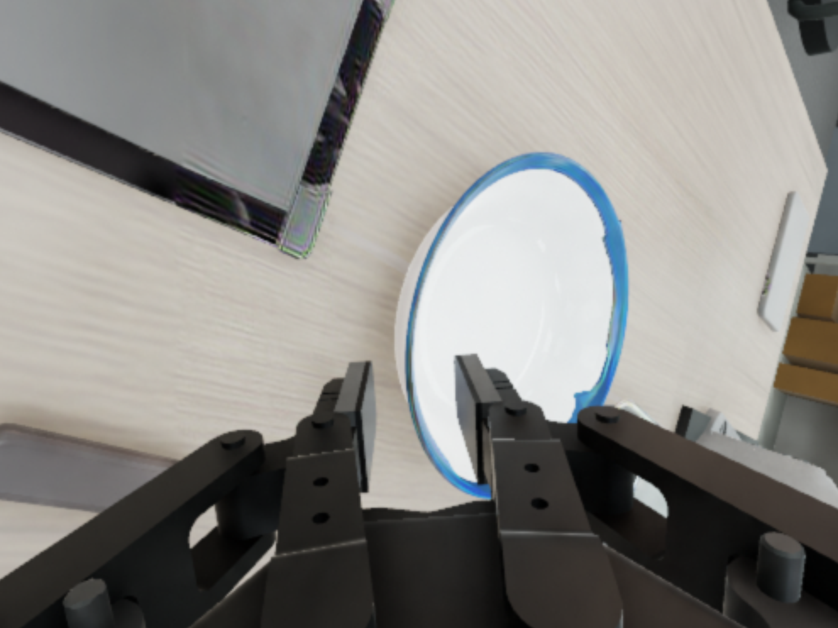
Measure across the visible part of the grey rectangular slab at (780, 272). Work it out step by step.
Actual span: about 13.9 cm
Endpoints: (767, 326), (800, 196)
Span in the image = sqrt((800 - 767)^2 + (326 - 196)^2) = 134 px
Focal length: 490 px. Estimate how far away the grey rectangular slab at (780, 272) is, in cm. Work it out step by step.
Distance from the camera = focal length * actual span / span in the image = 490 * 13.9 / 134 = 50.8 cm
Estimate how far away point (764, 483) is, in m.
0.08
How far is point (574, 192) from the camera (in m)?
0.22
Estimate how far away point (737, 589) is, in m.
0.07
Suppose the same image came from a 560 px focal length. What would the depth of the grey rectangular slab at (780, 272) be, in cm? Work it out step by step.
Distance from the camera = focal length * actual span / span in the image = 560 * 13.9 / 134 = 58.1 cm
